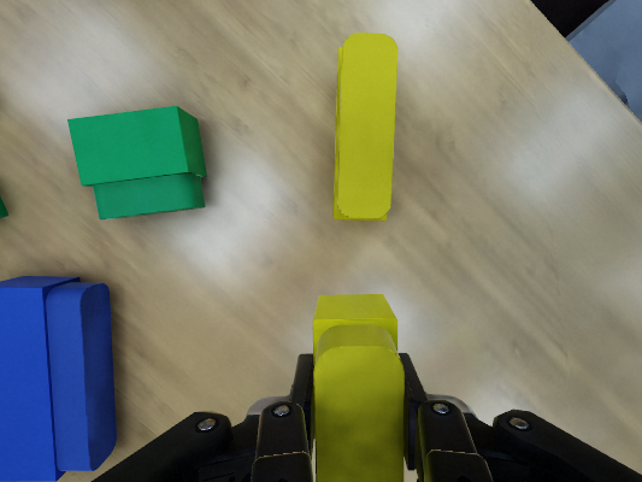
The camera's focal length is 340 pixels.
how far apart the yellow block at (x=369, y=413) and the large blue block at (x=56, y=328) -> About 21.0cm apart.
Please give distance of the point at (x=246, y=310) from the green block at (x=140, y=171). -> Roughly 11.1cm in a straight line.
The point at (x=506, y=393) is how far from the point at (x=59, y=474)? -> I'd say 31.0cm.
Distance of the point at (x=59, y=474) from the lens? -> I'd say 22.9cm.
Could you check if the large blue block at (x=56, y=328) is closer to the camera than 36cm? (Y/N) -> Y
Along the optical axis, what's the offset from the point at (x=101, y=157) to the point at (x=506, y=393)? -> Looks like 4.1cm.
